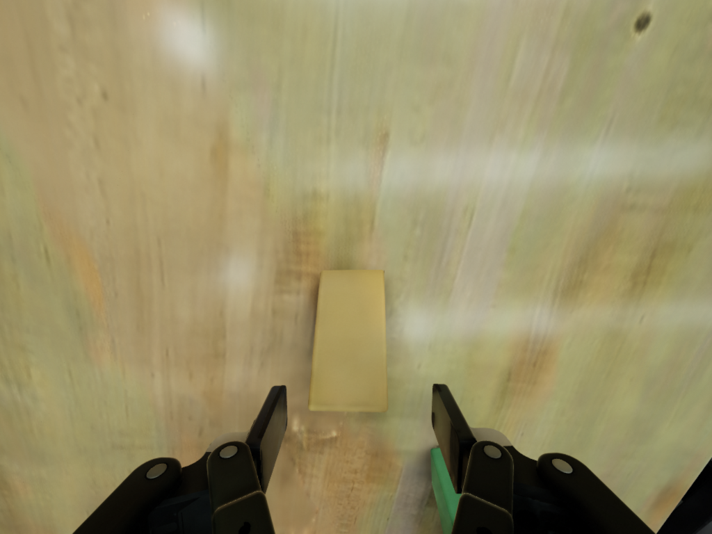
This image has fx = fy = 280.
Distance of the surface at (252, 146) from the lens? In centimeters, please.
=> 14.1 cm
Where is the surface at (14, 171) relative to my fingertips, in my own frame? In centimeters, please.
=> left by 17.5 cm, then up by 11.1 cm, then forward by 1.8 cm
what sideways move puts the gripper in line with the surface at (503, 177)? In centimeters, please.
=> right by 7.6 cm
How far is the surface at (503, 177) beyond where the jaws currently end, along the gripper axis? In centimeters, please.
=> 2.2 cm
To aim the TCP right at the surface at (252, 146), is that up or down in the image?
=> up
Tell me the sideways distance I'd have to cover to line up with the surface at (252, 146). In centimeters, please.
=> left by 5.4 cm
